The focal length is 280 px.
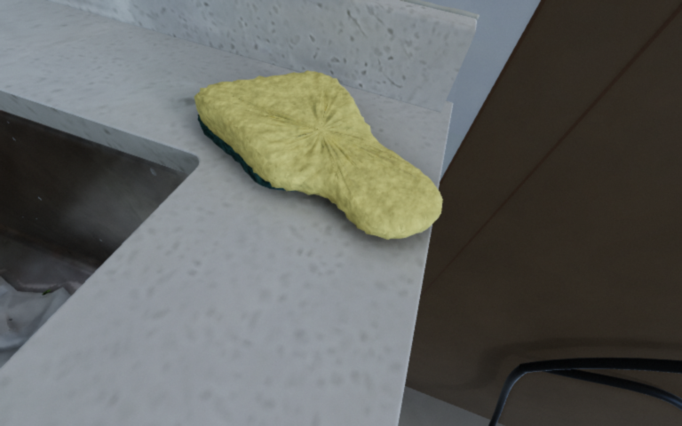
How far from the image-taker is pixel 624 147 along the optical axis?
0.161m

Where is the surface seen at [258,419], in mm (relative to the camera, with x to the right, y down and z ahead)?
(-21, 52, 71)

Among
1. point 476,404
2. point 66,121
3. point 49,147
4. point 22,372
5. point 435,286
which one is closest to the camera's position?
point 22,372

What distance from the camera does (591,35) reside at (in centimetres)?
13.0

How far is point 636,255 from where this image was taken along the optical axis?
0.699 ft

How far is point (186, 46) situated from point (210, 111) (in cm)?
10.1

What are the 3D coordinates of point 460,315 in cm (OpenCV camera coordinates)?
(16.0, 13.7, 37.7)

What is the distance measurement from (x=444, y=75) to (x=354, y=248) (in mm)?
109

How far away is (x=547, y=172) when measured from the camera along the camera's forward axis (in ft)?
0.613

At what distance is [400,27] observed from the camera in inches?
5.48

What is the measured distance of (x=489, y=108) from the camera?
0.168m

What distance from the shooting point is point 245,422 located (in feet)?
0.229

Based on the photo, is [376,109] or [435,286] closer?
[376,109]

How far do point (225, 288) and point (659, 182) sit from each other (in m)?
0.245

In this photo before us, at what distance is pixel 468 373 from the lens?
544 mm

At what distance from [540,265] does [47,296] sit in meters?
0.470

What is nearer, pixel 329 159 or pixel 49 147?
pixel 329 159
